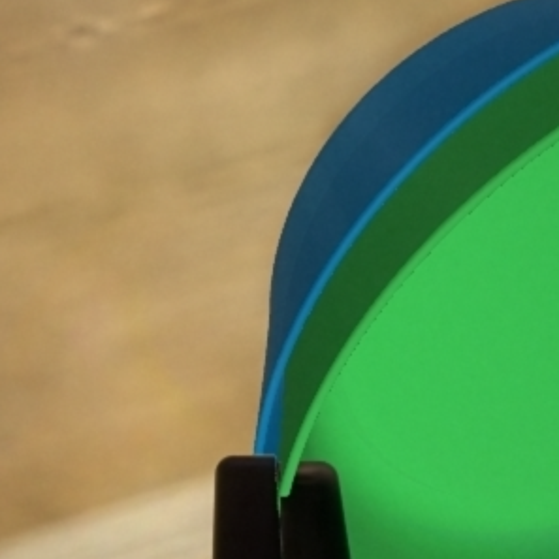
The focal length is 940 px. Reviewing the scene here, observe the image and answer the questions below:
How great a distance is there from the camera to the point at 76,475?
16.3cm

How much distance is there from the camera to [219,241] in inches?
5.85

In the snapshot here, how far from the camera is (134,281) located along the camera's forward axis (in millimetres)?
149

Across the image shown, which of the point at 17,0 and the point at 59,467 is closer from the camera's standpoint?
the point at 17,0

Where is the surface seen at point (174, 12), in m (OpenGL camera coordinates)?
(-0.015, 0.037, -0.131)

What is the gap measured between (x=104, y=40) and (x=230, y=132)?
2.3 centimetres

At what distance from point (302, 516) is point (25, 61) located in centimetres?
7.4

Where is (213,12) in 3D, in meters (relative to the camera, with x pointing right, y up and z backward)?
(-0.009, 0.037, -0.132)

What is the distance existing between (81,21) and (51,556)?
0.317 ft

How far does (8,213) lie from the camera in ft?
0.457

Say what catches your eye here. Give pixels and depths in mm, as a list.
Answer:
- blue bowl [409, 98]: 116 mm

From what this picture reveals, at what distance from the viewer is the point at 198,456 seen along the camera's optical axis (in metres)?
0.167

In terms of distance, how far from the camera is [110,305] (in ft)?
0.491

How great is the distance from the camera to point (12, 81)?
13.1 cm

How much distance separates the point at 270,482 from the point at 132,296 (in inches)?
2.30

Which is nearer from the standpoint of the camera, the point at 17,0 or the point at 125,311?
the point at 17,0

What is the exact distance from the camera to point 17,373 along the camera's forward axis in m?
0.152
